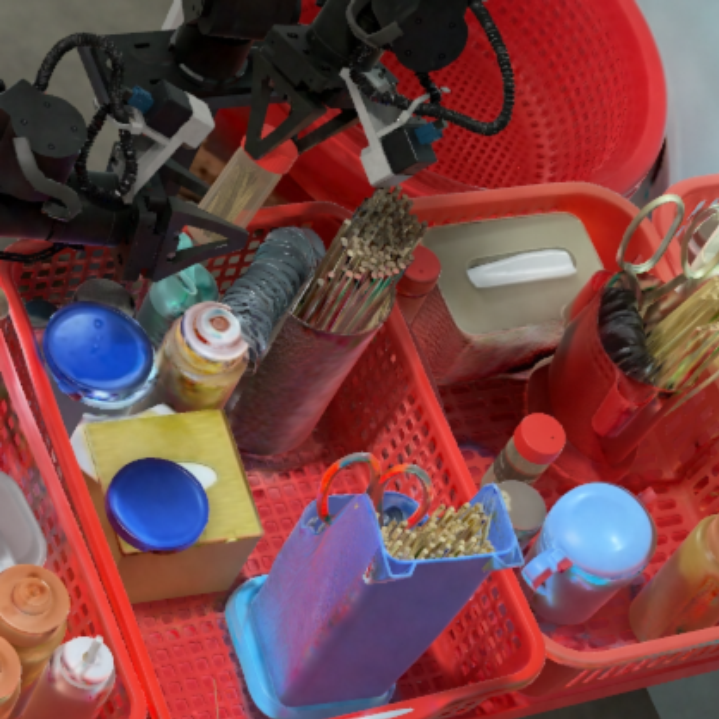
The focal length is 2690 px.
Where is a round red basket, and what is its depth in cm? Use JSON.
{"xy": [640, 150], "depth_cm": 272.1}
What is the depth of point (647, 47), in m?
2.816
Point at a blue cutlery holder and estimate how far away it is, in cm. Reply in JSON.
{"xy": [289, 632], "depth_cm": 210.4}
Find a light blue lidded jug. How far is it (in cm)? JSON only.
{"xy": [571, 582], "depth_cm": 224.2}
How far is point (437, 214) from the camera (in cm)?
238.5
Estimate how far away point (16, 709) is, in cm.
202.1
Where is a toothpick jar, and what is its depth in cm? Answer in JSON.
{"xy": [234, 203], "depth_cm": 207.5}
